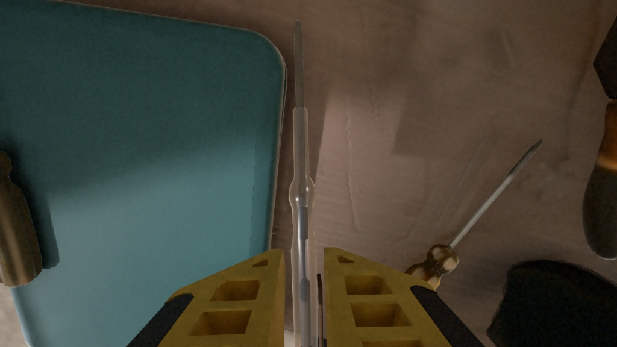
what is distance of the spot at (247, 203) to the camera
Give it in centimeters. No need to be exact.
13
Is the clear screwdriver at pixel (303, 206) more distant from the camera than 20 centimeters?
No.
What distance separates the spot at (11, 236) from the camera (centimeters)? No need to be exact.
12
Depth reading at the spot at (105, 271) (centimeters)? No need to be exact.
14
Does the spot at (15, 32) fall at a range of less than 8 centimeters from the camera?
No.
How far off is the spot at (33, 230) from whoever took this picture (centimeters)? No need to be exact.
13
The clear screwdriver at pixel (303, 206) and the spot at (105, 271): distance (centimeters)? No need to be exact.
13
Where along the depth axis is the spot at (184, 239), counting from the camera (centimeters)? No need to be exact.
13
